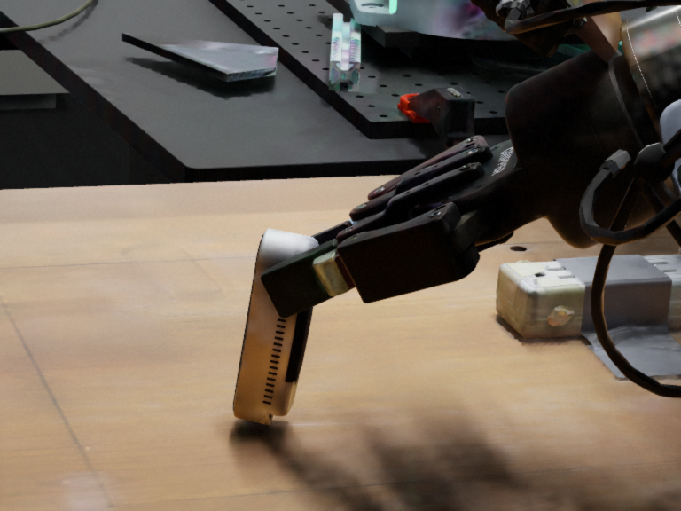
<question>How far is the small silver bar at (263, 376) from me, looking through this camera?</question>
<answer>Its depth is about 1.001 meters.</answer>
<question>the depth at point (567, 190)?</question>
<answer>I'd say 0.926 meters.</answer>
<question>I'd like the distance from the camera to point (187, 463).</question>
<answer>Close to 0.978 meters.</answer>
<question>Give the 3D distance separating the small silver bar at (263, 376) and point (580, 162).</question>
<answer>approx 0.177 meters</answer>
<question>Depth of point (104, 381) from the viewer?</question>
<answer>I'd say 1.063 meters.</answer>
